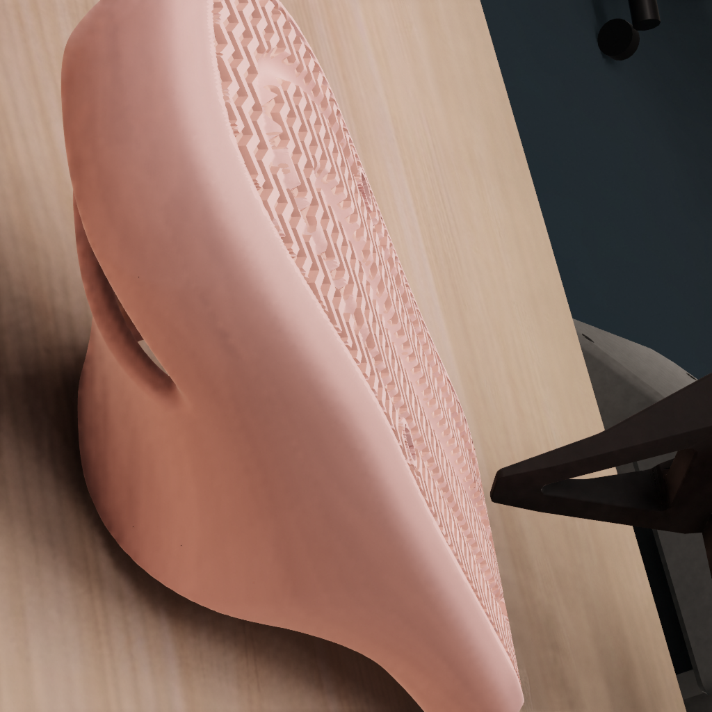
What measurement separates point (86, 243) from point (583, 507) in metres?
0.235

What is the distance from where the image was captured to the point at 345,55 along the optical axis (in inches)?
26.70

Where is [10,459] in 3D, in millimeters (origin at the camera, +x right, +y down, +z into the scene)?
(-79, 24, 448)

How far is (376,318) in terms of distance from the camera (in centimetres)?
41.8

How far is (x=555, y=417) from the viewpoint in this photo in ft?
2.323

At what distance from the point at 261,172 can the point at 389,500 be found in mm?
78

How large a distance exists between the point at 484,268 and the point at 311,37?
108 mm

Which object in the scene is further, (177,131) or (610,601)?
(610,601)

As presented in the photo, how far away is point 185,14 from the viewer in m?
0.374

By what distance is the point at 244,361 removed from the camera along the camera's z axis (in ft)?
1.221

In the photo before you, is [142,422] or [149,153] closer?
[149,153]

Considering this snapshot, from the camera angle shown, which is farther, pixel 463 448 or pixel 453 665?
pixel 463 448

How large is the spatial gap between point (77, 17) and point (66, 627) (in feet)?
0.615

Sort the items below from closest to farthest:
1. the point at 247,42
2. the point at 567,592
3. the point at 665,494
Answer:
the point at 247,42 → the point at 665,494 → the point at 567,592

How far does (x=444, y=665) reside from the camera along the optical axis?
1.572ft

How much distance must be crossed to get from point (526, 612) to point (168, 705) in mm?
197

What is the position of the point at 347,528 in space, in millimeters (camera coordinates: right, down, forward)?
(-2, 36, 411)

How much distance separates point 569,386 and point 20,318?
305mm

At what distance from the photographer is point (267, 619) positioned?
0.452 meters

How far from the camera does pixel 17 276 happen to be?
1.563 ft

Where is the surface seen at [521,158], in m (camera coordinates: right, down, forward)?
(0.066, -0.079, 0.777)

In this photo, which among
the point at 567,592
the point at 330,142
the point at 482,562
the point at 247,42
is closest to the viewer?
the point at 247,42

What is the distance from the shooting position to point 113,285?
37.6 cm
